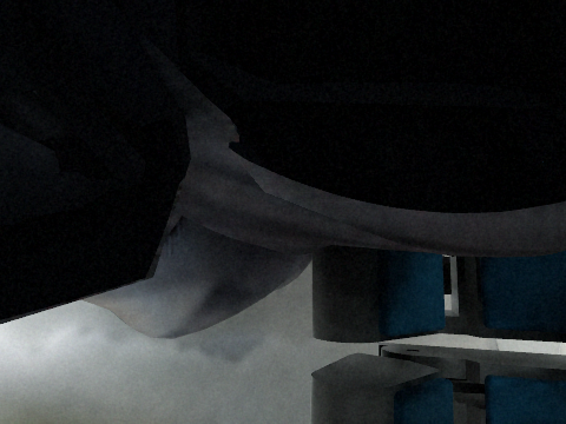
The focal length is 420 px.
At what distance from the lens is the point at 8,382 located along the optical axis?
172mm

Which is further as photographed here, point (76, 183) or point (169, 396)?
point (169, 396)

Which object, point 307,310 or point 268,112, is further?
point 307,310

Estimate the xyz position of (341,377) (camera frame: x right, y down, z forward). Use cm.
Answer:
(1.0, 2.8, 7.0)

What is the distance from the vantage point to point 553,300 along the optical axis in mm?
86

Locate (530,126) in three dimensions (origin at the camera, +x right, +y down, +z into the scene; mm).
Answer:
(32, -11, 55)

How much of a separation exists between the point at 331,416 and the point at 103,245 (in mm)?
57

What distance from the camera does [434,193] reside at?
6.6cm

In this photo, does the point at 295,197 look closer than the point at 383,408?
Yes

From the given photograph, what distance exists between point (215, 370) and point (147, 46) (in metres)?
0.207

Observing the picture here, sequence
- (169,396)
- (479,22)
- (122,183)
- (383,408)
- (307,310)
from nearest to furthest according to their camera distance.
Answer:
(122,183) < (479,22) < (383,408) < (169,396) < (307,310)

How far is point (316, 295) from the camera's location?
81mm

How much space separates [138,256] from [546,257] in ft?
0.303

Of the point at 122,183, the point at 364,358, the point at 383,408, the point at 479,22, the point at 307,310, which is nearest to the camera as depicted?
the point at 122,183

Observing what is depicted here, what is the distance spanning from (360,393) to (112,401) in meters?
0.161

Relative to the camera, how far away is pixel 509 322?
0.289 feet

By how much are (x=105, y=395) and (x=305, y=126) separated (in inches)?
6.76

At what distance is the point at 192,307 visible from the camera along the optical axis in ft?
0.271

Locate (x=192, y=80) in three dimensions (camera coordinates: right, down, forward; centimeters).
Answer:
(-1.2, -1.7, 5.3)

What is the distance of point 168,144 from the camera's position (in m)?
0.019

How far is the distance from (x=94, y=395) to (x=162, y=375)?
29 mm

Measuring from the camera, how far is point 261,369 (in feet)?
0.695

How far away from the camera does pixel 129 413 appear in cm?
18.8
